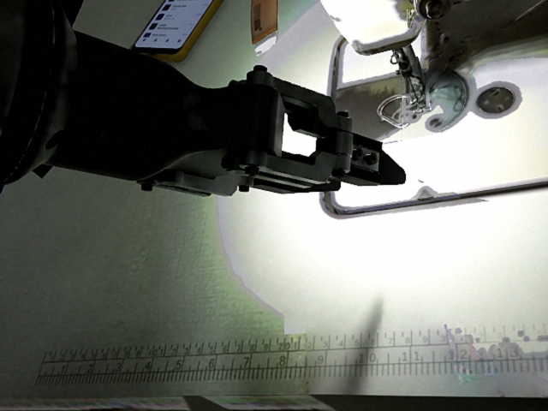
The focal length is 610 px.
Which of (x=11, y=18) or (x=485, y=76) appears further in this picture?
(x=485, y=76)

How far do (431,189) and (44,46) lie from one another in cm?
27.1

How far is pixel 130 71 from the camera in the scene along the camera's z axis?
0.707 feet

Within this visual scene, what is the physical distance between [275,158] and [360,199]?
188 mm

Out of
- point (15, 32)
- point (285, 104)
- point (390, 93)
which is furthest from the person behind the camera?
point (390, 93)

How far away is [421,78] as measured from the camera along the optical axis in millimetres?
423

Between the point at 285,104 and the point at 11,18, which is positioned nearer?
the point at 11,18

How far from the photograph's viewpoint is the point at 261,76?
22.9 cm

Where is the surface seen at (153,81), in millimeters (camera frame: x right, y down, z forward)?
(-43, -44, 221)

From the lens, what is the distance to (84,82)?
0.200m

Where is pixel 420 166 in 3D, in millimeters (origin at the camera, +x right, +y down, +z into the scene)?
(97, -26, 405)

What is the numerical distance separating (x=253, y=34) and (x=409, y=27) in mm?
87

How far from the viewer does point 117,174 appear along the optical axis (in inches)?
9.05

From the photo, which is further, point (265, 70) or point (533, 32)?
point (533, 32)

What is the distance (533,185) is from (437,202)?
0.058 meters

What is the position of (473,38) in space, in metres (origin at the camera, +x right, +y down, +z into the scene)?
(0.145, -0.122, 0.447)

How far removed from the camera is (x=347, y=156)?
25.5 centimetres

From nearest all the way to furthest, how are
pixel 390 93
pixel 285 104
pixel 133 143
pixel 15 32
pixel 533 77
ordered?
1. pixel 15 32
2. pixel 133 143
3. pixel 285 104
4. pixel 533 77
5. pixel 390 93

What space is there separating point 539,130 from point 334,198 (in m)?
0.136

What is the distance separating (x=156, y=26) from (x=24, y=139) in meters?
0.479

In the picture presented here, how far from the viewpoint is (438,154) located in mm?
404

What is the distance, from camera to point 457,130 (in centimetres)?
40.8

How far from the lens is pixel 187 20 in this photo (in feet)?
2.011
